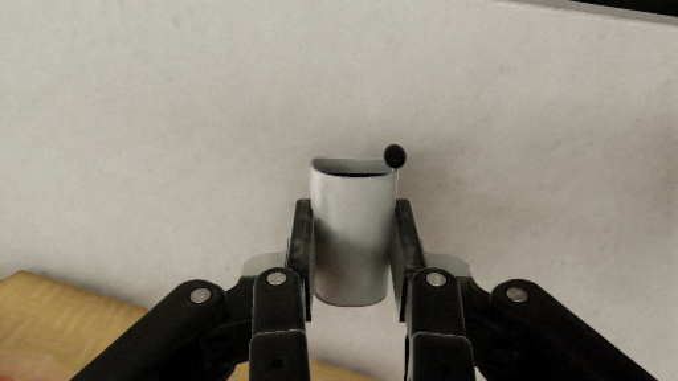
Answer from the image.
<question>What's the distance to the small white cylinder at column 362, row 250 from the camera position? No need to be exact.</question>
<answer>Approx. 0.15 m.</answer>
<question>Please tell me the depth of the surface at column 543, row 163 as seen from the camera. No need to be exact.</question>
<answer>Approx. 0.19 m.</answer>
<question>I need to know: is the surface at column 567, row 302 over 0.094 m from the camera? Reply YES or NO.</question>
<answer>YES.</answer>
<question>Out of the surface at column 69, row 72 and the surface at column 23, row 241, which one is the farther away?</question>
<answer>The surface at column 23, row 241.</answer>
